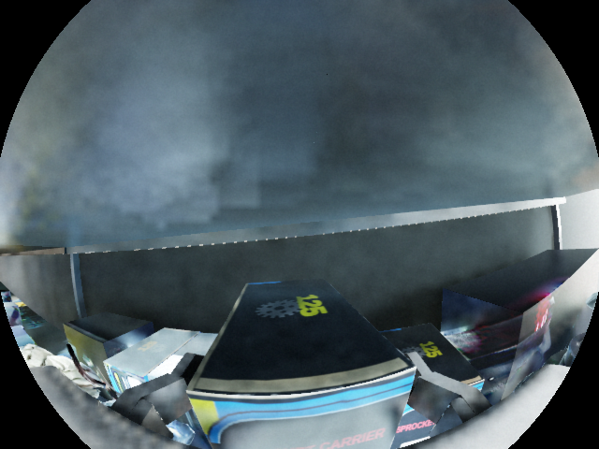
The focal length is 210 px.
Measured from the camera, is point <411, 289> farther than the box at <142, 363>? yes
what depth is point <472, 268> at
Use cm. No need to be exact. 33 cm
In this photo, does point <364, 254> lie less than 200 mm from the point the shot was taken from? no
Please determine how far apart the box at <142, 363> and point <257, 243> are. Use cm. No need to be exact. 26 cm
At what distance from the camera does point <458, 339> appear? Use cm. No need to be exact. 22 cm
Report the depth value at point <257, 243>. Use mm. 356 mm
